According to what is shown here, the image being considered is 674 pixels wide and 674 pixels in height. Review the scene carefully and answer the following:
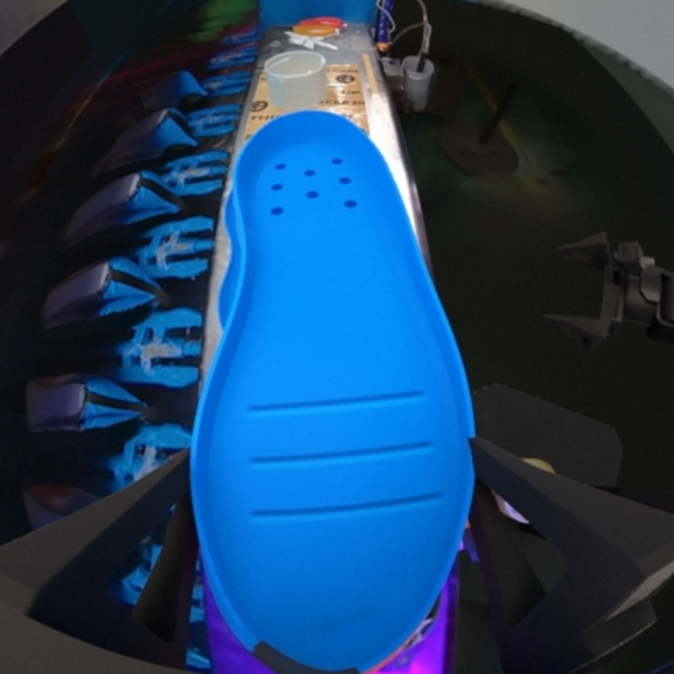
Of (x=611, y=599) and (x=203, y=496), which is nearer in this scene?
(x=611, y=599)

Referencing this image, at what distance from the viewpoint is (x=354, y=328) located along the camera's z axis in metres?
0.12

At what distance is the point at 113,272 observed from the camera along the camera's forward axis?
12.84 inches

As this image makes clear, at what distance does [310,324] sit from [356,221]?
0.167 feet

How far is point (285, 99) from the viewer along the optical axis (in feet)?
1.41

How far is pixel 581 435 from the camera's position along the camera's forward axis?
84.0 cm

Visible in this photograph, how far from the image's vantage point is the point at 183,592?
7.3 centimetres

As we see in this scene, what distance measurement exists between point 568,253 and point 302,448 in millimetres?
465

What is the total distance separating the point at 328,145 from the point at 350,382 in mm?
134

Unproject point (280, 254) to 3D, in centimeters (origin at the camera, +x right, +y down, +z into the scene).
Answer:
(-2.2, -3.3, 13.3)

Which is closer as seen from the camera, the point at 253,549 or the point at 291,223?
the point at 253,549

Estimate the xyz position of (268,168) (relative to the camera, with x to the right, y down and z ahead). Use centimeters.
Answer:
(-3.5, -8.6, 16.1)

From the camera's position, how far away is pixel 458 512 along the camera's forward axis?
3.49 inches

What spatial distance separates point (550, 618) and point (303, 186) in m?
0.18

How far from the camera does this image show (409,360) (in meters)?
0.12

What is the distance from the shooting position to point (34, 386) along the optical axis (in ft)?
1.09
